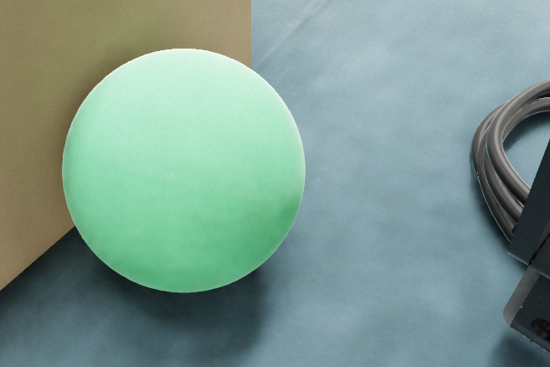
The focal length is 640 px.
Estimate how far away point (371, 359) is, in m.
0.170
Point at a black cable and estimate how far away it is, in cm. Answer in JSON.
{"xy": [507, 188], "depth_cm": 19.5}
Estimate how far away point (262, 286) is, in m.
0.186
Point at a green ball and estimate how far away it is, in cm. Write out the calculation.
Pixel: (196, 217)
Opposite edges: (97, 84), (269, 256)
Apparent size = sqrt((269 - 97)**2 + (256 - 84)**2) = 243 px
Actual size ~ 5.8 cm
Depth = focal length * actual size / apparent size = 640 * 5.8 / 243 = 15.3 cm
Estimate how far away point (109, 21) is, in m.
0.171
